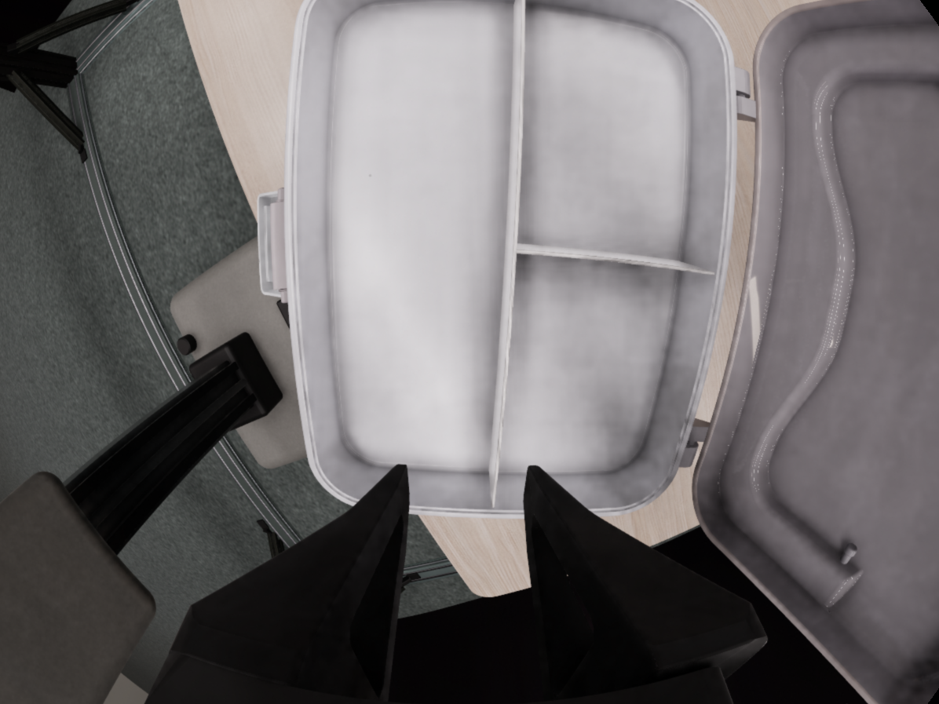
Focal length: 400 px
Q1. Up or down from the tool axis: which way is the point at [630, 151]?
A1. The gripper should go up.

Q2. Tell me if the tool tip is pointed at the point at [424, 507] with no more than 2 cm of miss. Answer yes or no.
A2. No.

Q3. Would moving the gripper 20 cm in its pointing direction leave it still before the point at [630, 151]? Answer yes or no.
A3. No.

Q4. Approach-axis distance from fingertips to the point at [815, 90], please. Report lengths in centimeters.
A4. 2.6 cm from the fingertips.

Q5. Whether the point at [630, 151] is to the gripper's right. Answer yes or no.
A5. Yes.

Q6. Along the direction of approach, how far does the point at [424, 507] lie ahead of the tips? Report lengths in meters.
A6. It's 0.033 m.

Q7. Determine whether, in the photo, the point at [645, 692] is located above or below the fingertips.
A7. In the photo, the point at [645, 692] is below the fingertips.

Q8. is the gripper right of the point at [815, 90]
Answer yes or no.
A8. No.

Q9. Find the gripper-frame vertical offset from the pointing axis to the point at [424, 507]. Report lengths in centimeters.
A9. You'd move 4.5 cm down.

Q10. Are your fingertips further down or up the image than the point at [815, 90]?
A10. In the image, the fingertips appear further down.

